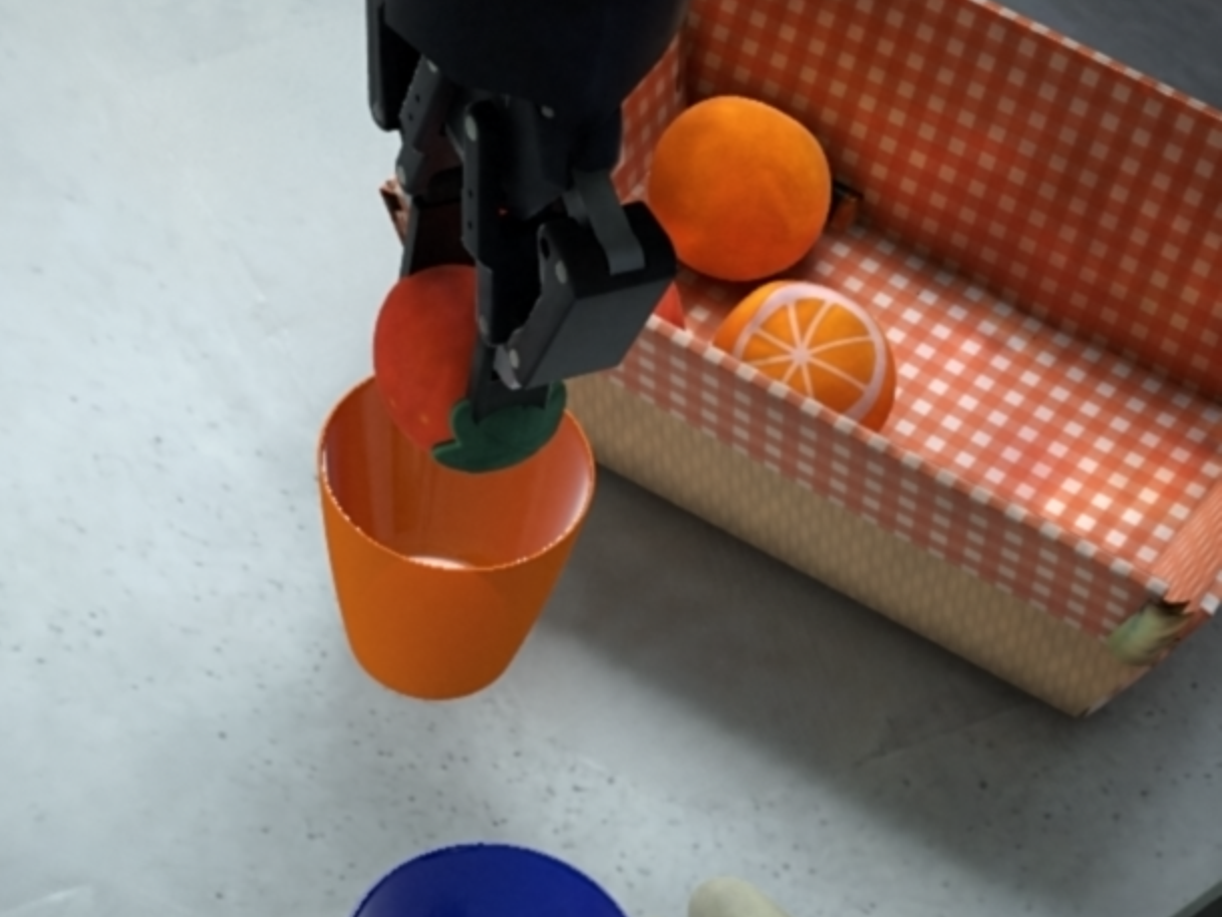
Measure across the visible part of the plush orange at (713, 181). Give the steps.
True size ≈ 5.7 cm
Endpoints: (652, 161), (826, 219)
Apparent size = √((826 − 652)² + (219 − 161)²) = 183 px
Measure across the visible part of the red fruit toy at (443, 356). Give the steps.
True size ≈ 5.8 cm
Endpoints: (391, 289), (524, 461)
Apparent size = √((524 − 391)² + (461 − 289)²) = 217 px
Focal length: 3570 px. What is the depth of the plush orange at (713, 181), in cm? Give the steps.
Distance = focal length × true size / apparent size = 3570 × 5.7 / 183 = 111.2 cm
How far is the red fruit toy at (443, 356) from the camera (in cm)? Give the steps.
Distance = focal length × true size / apparent size = 3570 × 5.8 / 217 = 95.4 cm
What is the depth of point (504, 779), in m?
1.027
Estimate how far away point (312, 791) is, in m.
1.022
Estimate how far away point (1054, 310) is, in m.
1.126
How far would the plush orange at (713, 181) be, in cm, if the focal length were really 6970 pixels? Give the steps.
Distance = focal length × true size / apparent size = 6970 × 5.7 / 183 = 217.1 cm
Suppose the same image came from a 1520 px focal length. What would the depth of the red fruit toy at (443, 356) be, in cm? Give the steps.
Distance = focal length × true size / apparent size = 1520 × 5.8 / 217 = 40.6 cm
